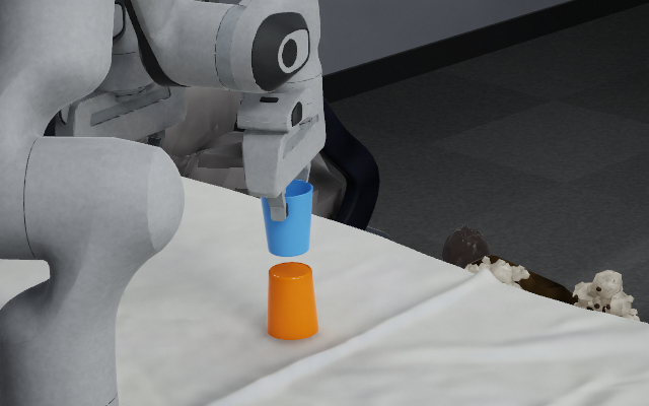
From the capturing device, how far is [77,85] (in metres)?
1.907

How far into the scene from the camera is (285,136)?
2.422m

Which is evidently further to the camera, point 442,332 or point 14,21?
point 442,332

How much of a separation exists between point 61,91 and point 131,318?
791mm

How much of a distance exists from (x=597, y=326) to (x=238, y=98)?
3.829 ft

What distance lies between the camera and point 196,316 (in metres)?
2.658

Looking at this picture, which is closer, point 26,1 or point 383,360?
point 26,1

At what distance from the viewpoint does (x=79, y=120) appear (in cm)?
254.1

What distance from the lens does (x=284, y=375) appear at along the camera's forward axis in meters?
2.472

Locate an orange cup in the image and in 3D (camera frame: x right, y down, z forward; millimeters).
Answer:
(283, 284), at (-49, 97, 2554)

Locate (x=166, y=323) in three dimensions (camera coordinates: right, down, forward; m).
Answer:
(-0.194, 0.148, 2.639)

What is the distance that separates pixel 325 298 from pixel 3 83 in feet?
2.927

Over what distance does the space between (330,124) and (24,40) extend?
1.460m

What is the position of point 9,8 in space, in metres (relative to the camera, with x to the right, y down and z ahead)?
(-0.279, -0.172, 1.895)

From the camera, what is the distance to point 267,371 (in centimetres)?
248.5

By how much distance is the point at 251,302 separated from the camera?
269.1cm

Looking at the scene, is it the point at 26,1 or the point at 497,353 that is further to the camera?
the point at 497,353

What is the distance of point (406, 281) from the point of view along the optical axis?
2.739 m
